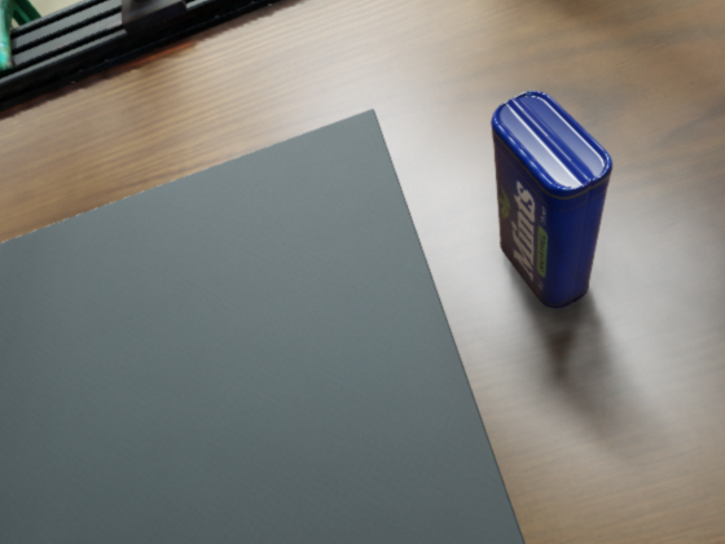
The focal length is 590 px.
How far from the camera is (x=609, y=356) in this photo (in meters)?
0.225

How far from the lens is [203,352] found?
172mm

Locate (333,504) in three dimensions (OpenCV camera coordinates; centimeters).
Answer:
(-0.7, 5.6, 14.2)

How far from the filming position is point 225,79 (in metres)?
0.359

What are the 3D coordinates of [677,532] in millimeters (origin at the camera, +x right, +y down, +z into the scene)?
(101, 84, 193)

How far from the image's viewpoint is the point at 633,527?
19.6cm

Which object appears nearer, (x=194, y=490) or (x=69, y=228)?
(x=194, y=490)

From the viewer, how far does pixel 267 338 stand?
0.169 m

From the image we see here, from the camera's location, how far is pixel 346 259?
176 millimetres

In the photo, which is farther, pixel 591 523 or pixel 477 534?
pixel 591 523

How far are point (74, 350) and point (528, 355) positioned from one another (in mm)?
163

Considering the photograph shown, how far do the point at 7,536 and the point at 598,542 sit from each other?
179 millimetres

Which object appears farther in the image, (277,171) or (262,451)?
(277,171)

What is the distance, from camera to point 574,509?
20.3 centimetres

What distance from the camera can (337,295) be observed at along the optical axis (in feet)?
0.559

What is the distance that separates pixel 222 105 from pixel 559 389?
24.6 centimetres

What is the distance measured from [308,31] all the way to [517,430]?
26.6 cm
